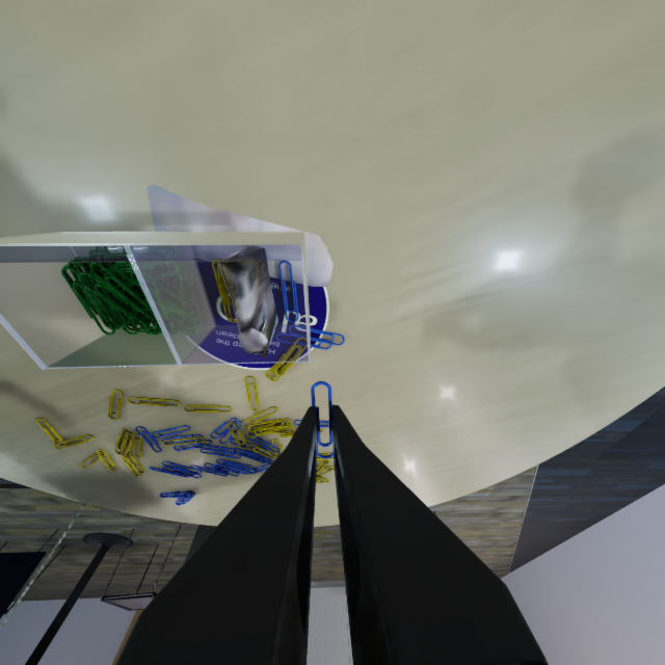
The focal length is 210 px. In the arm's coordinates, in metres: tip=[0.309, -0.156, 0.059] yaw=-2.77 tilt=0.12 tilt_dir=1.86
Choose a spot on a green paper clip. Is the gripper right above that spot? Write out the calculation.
Green paper clip: at (62, 272)
Where the gripper would land: (323, 322)
Offset right in the picture ≈ -0.165 m
Offset up in the picture ≈ 0.049 m
Picture right, in the arm's axes = (cos(yaw), sin(yaw)) = (cos(-2.77), sin(-2.77)) = (-0.932, -0.363)
Picture up, in the arm's axes = (-sin(yaw), cos(yaw)) = (0.363, -0.932)
Move = offset right · picture right + offset up · picture up = -0.165 · (-0.932, -0.363) + 0.049 · (0.363, -0.932) = (0.172, 0.014) m
Target = tip + move = (0.309, -0.156) + (0.172, 0.014) = (0.481, -0.142) m
Distance to move = √(0.172² + 0.014²) = 0.173 m
Lined up (within 0.02 m)? 0.173 ≥ 0.02, so no
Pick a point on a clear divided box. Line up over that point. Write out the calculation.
Clear divided box: at (32, 295)
Where the gripper would land: (323, 322)
Offset right in the picture ≈ -0.172 m
Offset up in the picture ≈ 0.040 m
Picture right, in the arm's axes = (cos(yaw), sin(yaw)) = (cos(-2.77), sin(-2.77)) = (-0.932, -0.363)
Picture up, in the arm's axes = (-sin(yaw), cos(yaw)) = (0.363, -0.932)
Move = offset right · picture right + offset up · picture up = -0.172 · (-0.932, -0.363) + 0.040 · (0.363, -0.932) = (0.175, 0.025) m
Target = tip + move = (0.309, -0.156) + (0.175, 0.025) = (0.484, -0.131) m
Distance to move = √(0.175² + 0.025²) = 0.177 m
Lined up before the move (within 0.02 m)? 0.177 ≥ 0.02, so no
